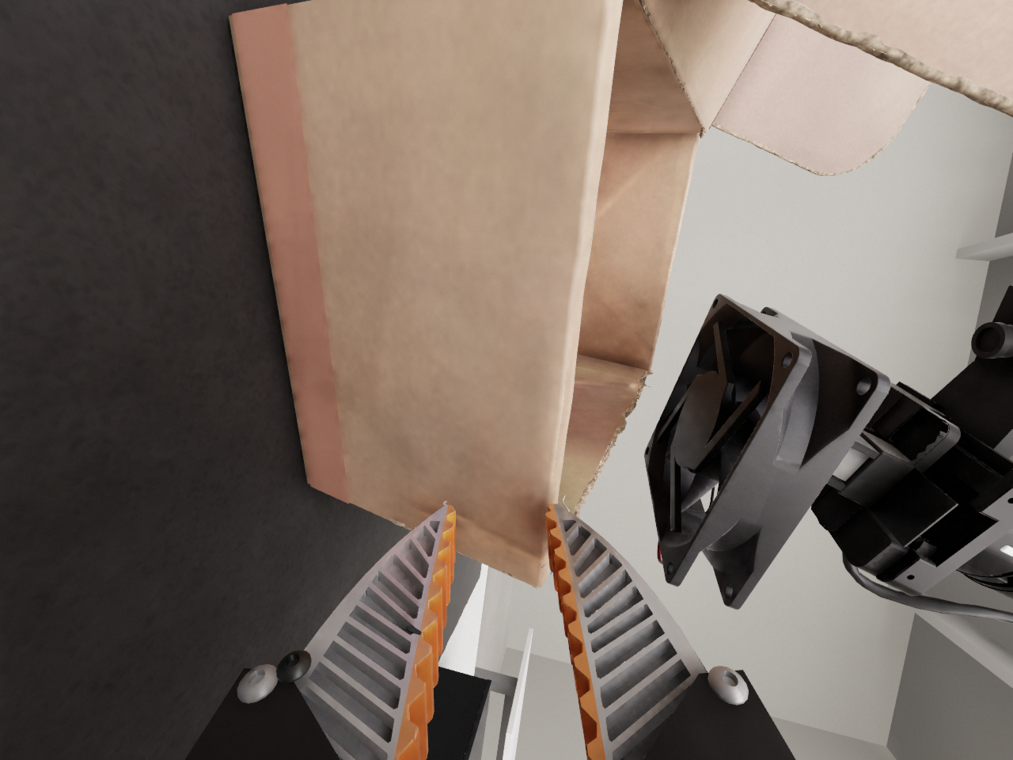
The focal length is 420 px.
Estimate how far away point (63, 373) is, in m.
0.07
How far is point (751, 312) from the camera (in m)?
0.16
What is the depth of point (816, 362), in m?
0.13
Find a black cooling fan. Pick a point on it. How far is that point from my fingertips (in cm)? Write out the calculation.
Where the fingertips would meet: at (498, 533), depth ≈ 9.5 cm
Black cooling fan: at (726, 415), depth ≈ 15.2 cm
Forward = object depth - fingertip depth = 15.2 - 9.5 = 5.7 cm
Right of the fingertips ≈ 8.1 cm
Down from the fingertips ≈ -2.2 cm
Straight-line distance = √(forward² + right² + down²) = √(5.7² + 8.1² + (-2.2)²) = 10.1 cm
